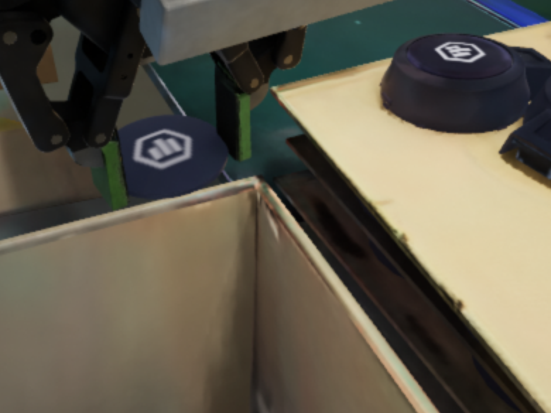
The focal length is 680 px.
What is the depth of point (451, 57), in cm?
43.1
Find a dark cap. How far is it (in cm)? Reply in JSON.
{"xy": [160, 166], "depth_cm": 32.6}
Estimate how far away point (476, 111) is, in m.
0.41
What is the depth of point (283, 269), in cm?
43.5
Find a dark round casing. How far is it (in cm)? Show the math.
Location: (435, 55)
Edges: (406, 56), (511, 56)
Size in the image = 511 − 406 = 105 px
True size ≈ 6.5 cm
Depth = focal length × true size / size in the image = 680 × 6.5 / 105 = 42.1 cm
